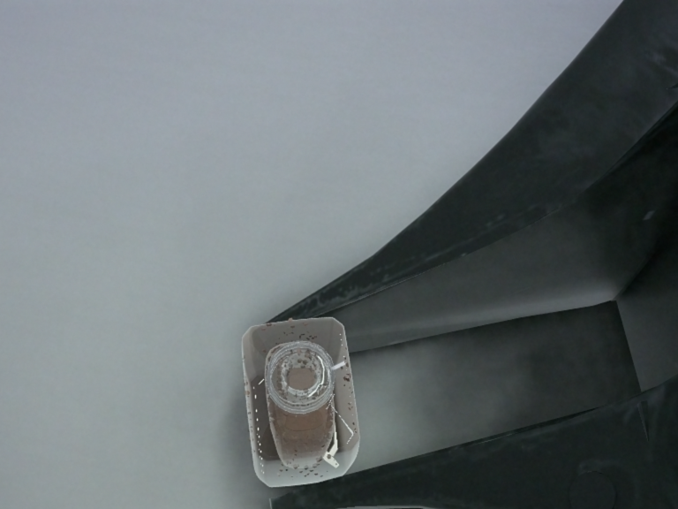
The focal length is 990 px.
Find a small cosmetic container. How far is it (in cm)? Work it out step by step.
Location: (315, 392)
Endpoints: (246, 407), (354, 394)
Apparent size = sqrt((354 - 246)^2 + (407 - 394)^2) = 109 px
Physical size: about 2.0 cm
Distance = focal length * physical size / apparent size = 990 * 2.0 / 109 = 18.2 cm
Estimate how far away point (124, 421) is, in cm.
21.8
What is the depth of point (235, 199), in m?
0.237
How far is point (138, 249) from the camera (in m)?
0.232
